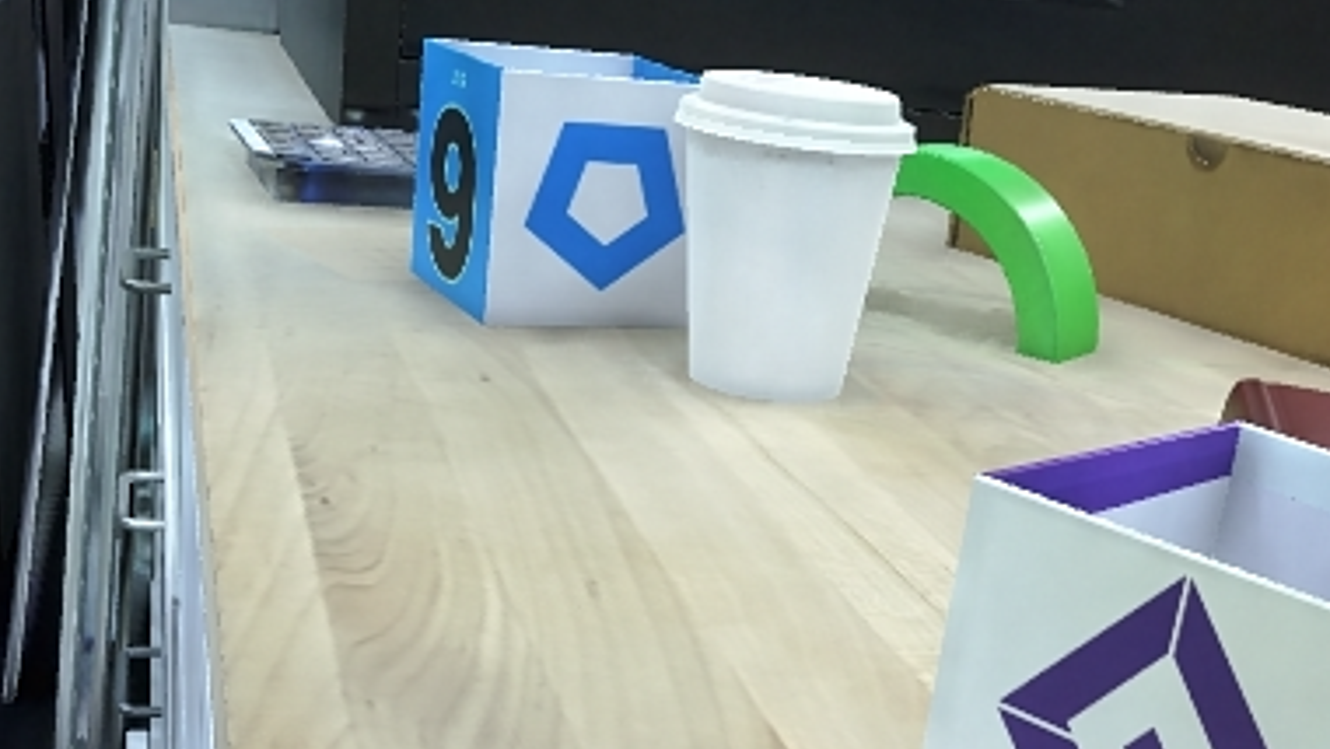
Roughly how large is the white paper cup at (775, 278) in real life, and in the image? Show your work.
True size ≈ 8.6 cm
Opposite edges: (760, 398), (793, 147)
Size in pixels = √((793 − 760)² + (398 − 147)²) = 253 px
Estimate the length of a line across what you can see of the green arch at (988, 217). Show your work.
True size ≈ 11.0 cm
Opposite edges: (929, 143), (1095, 351)
Size in pixels = √((1095 − 929)² + (351 − 143)²) = 266 px
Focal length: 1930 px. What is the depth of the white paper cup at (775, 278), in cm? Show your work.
Depth = focal length × true size ÷ size in pixels = 1930 × 8.6 ÷ 253 = 65.6 cm
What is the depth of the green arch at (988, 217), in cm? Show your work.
Depth = focal length × true size ÷ size in pixels = 1930 × 11.0 ÷ 266 = 79.8 cm
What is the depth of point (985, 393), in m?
0.708
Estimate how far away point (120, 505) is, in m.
1.242
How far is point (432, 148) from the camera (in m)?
0.748
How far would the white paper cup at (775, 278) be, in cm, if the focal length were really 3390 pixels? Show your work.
Depth = focal length × true size ÷ size in pixels = 3390 × 8.6 ÷ 253 = 115.2 cm
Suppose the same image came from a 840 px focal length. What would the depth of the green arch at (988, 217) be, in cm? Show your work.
Depth = focal length × true size ÷ size in pixels = 840 × 11.0 ÷ 266 = 34.7 cm
